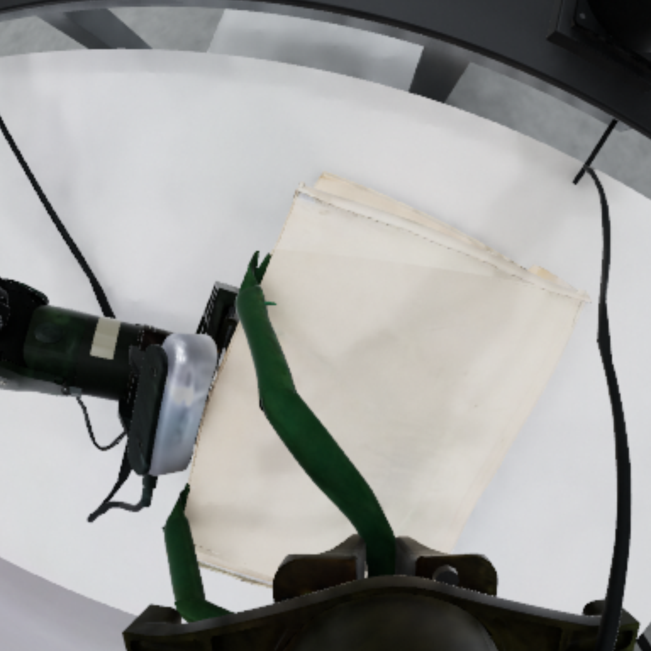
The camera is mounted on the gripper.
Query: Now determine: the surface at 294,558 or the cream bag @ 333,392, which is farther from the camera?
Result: the cream bag @ 333,392
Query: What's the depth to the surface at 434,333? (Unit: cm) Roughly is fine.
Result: about 27 centimetres
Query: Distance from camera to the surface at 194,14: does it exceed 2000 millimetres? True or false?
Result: false
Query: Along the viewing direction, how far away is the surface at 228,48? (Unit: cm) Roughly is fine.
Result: about 79 centimetres
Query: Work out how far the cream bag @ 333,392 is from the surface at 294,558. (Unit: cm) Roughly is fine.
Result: about 17 centimetres
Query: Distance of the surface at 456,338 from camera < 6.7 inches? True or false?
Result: false
